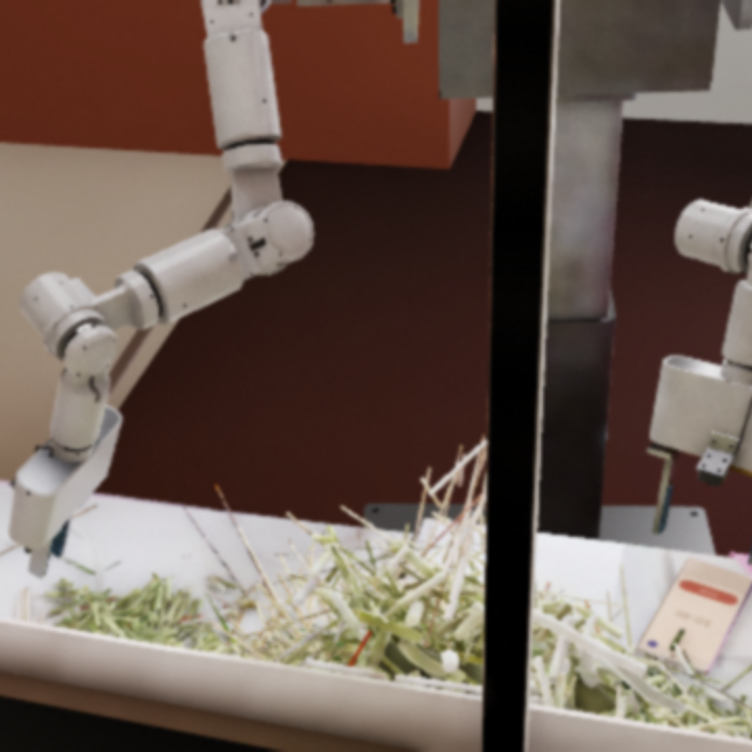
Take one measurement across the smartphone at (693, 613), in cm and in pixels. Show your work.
True size: about 7.6 cm
Edge pixels: (664, 598), (730, 632)
Apparent size = sqrt((730 - 664)^2 + (632 - 598)^2) = 74 px
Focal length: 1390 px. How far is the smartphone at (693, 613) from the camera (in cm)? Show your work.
Depth = focal length * true size / apparent size = 1390 * 7.6 / 74 = 142.8 cm
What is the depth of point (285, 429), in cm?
310.9
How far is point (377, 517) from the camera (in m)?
2.38
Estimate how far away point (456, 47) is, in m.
1.56
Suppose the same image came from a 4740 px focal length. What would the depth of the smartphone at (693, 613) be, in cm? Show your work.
Depth = focal length * true size / apparent size = 4740 * 7.6 / 74 = 486.8 cm
